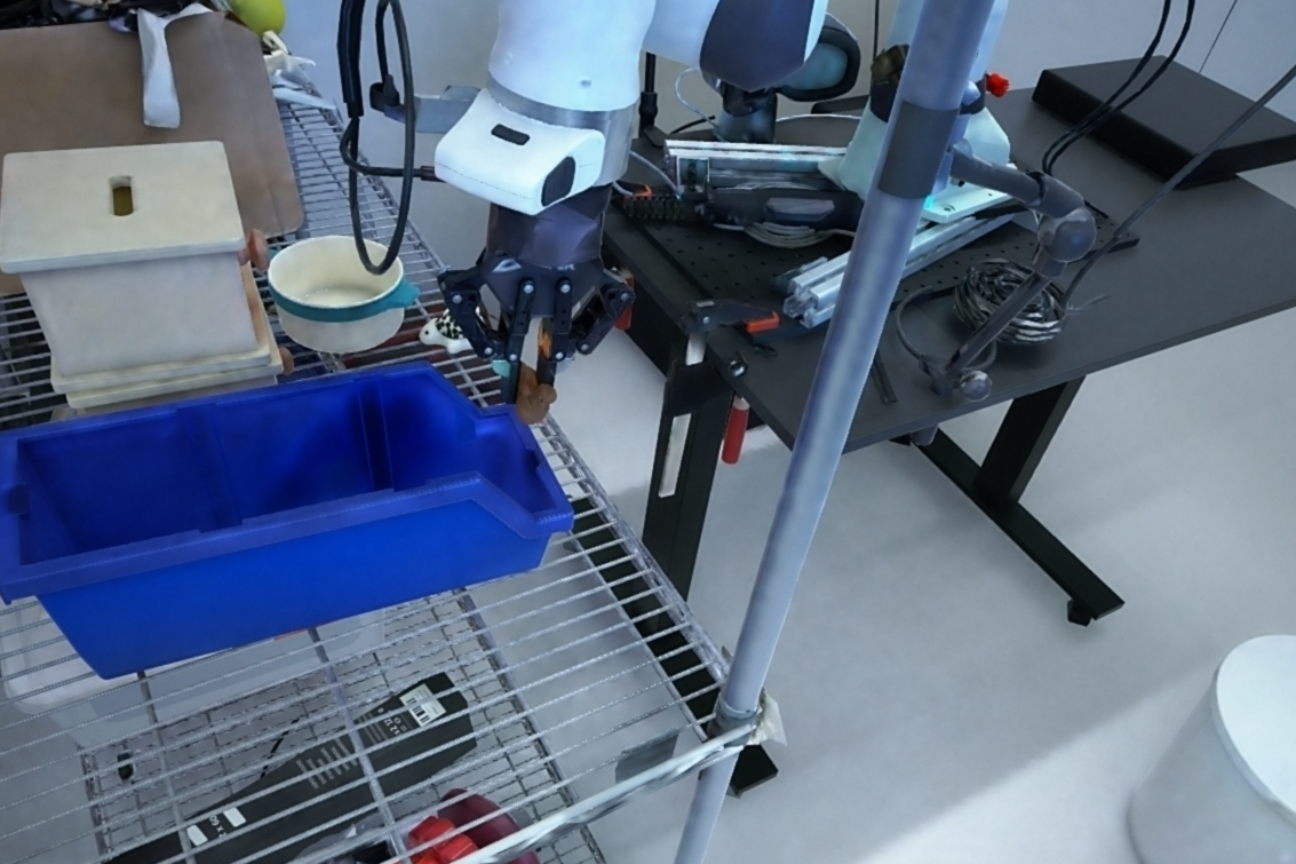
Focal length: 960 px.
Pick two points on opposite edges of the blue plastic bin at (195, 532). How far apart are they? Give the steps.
True size ≈ 17.7 cm
Opposite edges: (256, 388), (298, 630)
Size in pixels = √((298 − 256)² + (630 − 388)²) = 246 px
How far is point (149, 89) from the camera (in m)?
0.911
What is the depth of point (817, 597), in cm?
173.4
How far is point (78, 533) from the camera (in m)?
0.688
